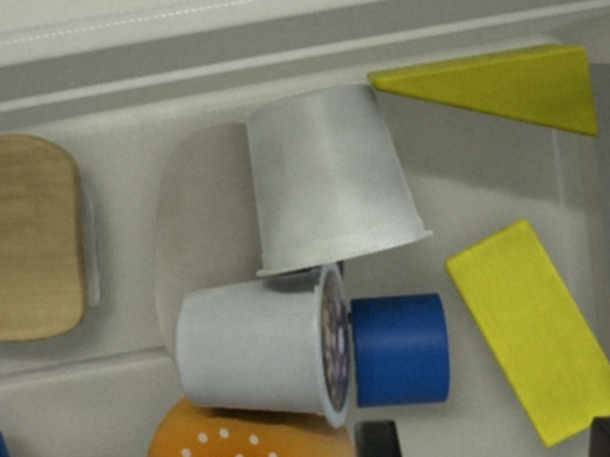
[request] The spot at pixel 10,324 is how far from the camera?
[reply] ~271 millimeters
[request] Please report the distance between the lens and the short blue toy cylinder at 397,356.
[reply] ~263 millimeters
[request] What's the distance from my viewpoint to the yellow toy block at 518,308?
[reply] ~266 millimeters
